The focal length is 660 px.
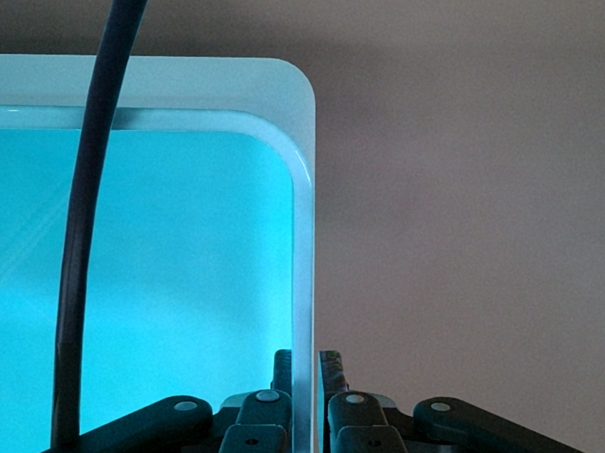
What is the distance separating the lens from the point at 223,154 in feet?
0.75

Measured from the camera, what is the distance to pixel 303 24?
29.5 centimetres

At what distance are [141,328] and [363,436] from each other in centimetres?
15.4

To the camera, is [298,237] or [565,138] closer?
[298,237]

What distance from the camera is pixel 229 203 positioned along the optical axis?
23.6 cm

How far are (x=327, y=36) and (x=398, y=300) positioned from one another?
132mm

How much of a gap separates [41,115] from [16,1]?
21.8 cm

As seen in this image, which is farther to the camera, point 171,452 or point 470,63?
point 470,63

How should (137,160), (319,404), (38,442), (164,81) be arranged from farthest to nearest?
(38,442), (137,160), (319,404), (164,81)

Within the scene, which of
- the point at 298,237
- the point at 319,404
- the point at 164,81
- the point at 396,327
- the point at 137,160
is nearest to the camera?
the point at 298,237

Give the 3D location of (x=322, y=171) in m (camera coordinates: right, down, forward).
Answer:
(0.009, -0.026, 0.315)

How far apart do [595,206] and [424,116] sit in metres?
0.09

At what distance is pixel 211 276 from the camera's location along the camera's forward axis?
248mm

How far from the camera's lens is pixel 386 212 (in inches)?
12.49

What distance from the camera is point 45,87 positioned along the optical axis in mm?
146

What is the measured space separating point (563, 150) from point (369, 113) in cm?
8.9

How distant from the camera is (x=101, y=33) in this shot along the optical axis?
30.7 cm

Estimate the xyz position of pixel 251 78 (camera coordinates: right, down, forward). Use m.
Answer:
(-0.012, -0.036, 0.163)

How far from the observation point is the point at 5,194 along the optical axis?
0.24 metres

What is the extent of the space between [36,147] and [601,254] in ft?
0.82

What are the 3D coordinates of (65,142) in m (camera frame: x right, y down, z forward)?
(-0.083, -0.029, 0.232)

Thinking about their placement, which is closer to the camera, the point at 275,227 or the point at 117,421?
the point at 117,421

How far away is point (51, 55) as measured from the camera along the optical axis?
21.4 centimetres
